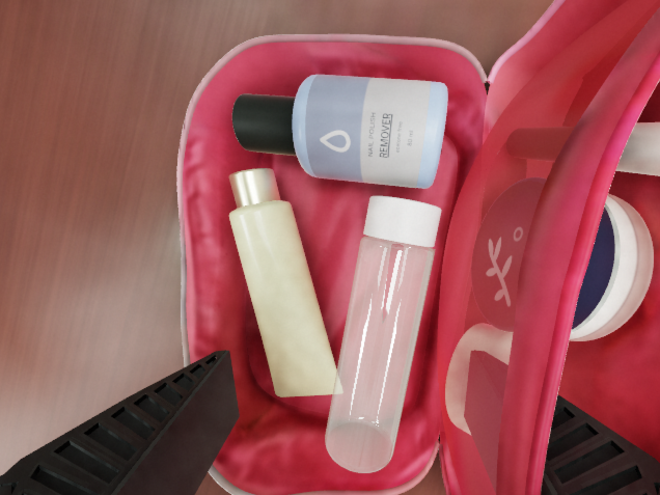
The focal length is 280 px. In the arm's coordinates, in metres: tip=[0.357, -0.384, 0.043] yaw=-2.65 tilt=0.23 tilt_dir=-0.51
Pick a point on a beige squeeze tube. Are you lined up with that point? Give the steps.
Beige squeeze tube: at (299, 313)
Going straight down, the gripper lands at: (361, 341)
Offset right in the image ≈ -0.037 m
Offset up in the image ≈ 0.006 m
Image right, in the arm's axes = (cos(yaw), sin(yaw)) = (cos(-2.65), sin(-2.65)) = (-0.882, -0.472)
Image up, in the arm's axes = (-sin(yaw), cos(yaw)) = (0.472, -0.882)
Move = offset right × image right + offset up × image up = -0.037 × (-0.882, -0.472) + 0.006 × (0.472, -0.882) = (0.035, 0.012) m
Goal = tip + move = (0.357, -0.384) + (0.035, 0.012) = (0.392, -0.372) m
Distance to move = √(0.035² + 0.012²) = 0.037 m
Lined up (within 0.02 m)? 0.037 ≥ 0.02, so no
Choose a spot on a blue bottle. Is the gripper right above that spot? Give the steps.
Blue bottle: at (346, 112)
Going straight down, the gripper lands at: (361, 341)
Offset right in the image ≈ -0.004 m
Offset up in the image ≈ 0.097 m
Image right, in the arm's axes = (cos(yaw), sin(yaw)) = (cos(-2.65), sin(-2.65)) = (-0.882, -0.472)
Image up, in the arm's axes = (-sin(yaw), cos(yaw)) = (0.472, -0.882)
Move = offset right × image right + offset up × image up = -0.004 × (-0.882, -0.472) + 0.097 × (0.472, -0.882) = (0.049, -0.084) m
Goal = tip + move = (0.357, -0.384) + (0.049, -0.084) = (0.406, -0.468) m
Distance to move = √(0.049² + (-0.084)²) = 0.097 m
Lined up (within 0.02 m)? 0.097 ≥ 0.02, so no
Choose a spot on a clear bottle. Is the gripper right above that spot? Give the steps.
Clear bottle: at (372, 382)
Going straight down, the gripper lands at: (361, 341)
Offset right in the image ≈ 0.005 m
Offset up in the image ≈ -0.018 m
Image right, in the arm's axes = (cos(yaw), sin(yaw)) = (cos(-2.65), sin(-2.65)) = (-0.882, -0.472)
Image up, in the arm's axes = (-sin(yaw), cos(yaw)) = (0.472, -0.882)
Move = offset right × image right + offset up × image up = 0.005 × (-0.882, -0.472) + (-0.018) × (0.472, -0.882) = (-0.013, 0.014) m
Goal = tip + move = (0.357, -0.384) + (-0.013, 0.014) = (0.344, -0.370) m
Distance to move = √((-0.013)² + 0.014²) = 0.019 m
Lined up (within 0.02 m)? 0.019 < 0.02, so yes
